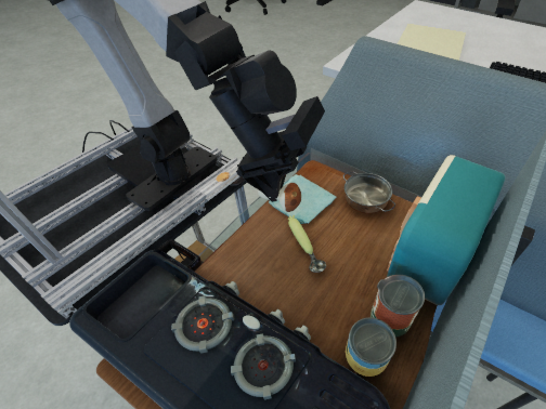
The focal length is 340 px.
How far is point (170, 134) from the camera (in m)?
0.627
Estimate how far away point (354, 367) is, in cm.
49.4
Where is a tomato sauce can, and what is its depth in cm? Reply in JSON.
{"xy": [401, 314], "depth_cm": 47.5}
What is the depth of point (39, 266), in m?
0.607
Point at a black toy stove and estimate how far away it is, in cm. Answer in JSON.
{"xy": [159, 343], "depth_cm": 47.8}
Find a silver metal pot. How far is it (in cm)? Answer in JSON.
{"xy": [364, 197], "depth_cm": 73.5}
